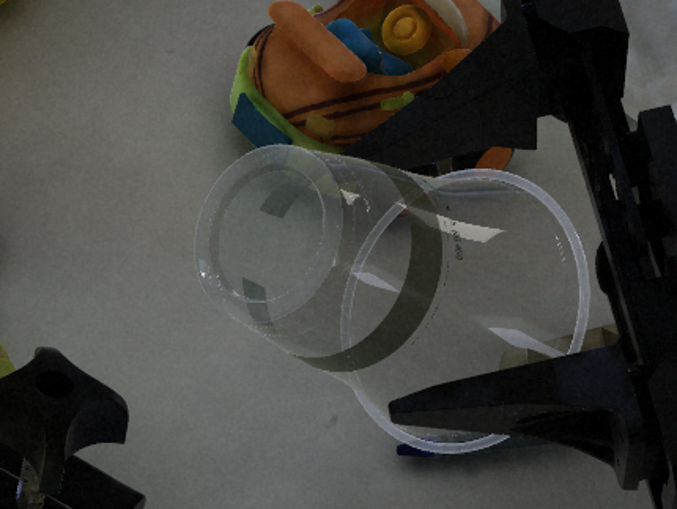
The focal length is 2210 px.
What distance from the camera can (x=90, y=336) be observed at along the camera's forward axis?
0.775 meters

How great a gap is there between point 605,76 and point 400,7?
17.6 cm

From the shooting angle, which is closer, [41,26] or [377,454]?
[377,454]

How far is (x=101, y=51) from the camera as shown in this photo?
0.892 metres

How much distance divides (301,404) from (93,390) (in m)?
0.193

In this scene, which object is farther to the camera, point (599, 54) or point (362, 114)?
point (362, 114)

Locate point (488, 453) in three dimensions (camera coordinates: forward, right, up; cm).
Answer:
(77.9, 5.3, -7.0)

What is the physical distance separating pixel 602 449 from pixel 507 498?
91mm

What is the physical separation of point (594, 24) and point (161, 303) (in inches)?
7.95

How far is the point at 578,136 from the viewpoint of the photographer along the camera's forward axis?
27.50 inches

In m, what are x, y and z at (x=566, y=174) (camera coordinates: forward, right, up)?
(0.903, 0.093, 0.033)

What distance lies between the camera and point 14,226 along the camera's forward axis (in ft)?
2.647

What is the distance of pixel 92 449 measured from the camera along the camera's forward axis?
738 mm

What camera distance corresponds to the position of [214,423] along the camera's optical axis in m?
0.759

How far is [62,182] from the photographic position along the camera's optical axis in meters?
0.830

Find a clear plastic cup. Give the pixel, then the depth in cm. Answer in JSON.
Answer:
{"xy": [334, 295], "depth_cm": 62.7}

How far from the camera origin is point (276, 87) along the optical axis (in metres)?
0.837

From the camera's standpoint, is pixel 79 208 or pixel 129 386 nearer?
pixel 129 386
